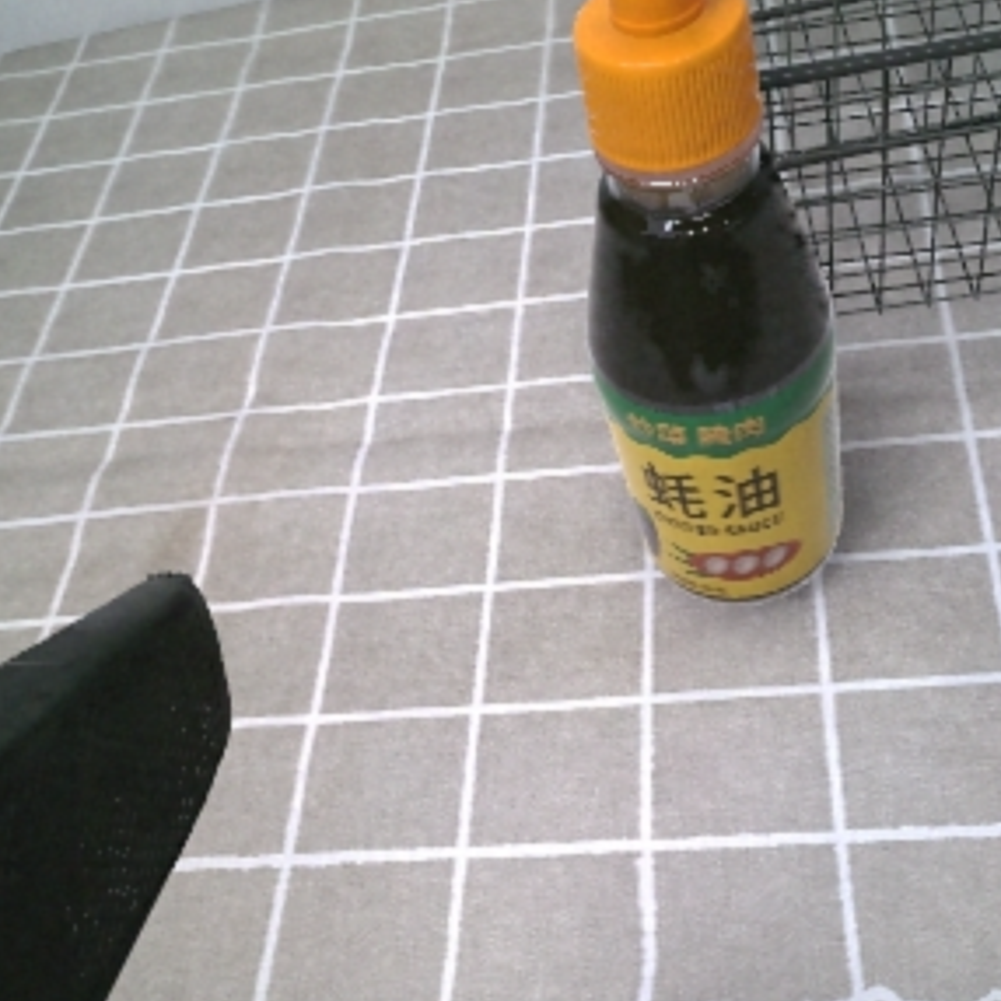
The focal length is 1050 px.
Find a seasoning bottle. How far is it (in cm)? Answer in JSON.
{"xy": [726, 316], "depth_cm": 20.3}
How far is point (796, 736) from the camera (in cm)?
26.8
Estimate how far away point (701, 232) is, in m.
0.19
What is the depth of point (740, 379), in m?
0.21
